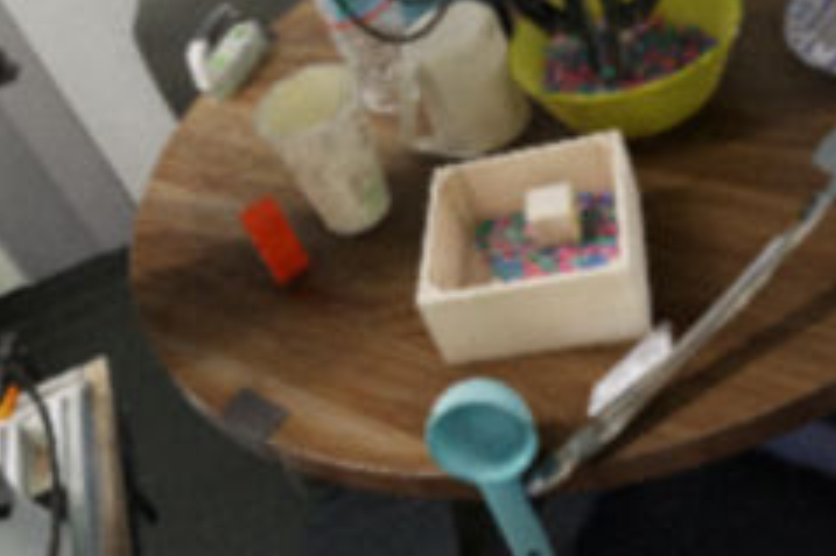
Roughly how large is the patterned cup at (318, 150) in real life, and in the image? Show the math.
Real span ≈ 13.4 cm
Endpoints: (298, 70), (340, 233)
Span in the image = √((340 − 298)² + (233 − 70)²) = 168 px
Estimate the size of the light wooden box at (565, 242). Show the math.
Real span ≈ 14.1 cm
Endpoints: (423, 262), (643, 232)
Span in the image = √((643 − 423)² + (262 − 232)²) = 222 px
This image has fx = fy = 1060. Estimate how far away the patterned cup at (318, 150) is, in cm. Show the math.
Distance = focal length × real span / span in the image = 1060 × 13.4 / 168 = 84.5 cm
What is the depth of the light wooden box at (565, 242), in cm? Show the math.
Distance = focal length × real span / span in the image = 1060 × 14.1 / 222 = 67.3 cm
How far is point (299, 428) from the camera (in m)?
0.705
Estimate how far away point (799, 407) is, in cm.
58.4
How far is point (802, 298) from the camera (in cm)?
62.9
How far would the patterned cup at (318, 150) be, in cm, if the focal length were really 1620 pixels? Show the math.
Distance = focal length × real span / span in the image = 1620 × 13.4 / 168 = 129.2 cm
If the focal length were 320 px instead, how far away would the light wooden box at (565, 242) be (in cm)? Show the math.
Distance = focal length × real span / span in the image = 320 × 14.1 / 222 = 20.3 cm
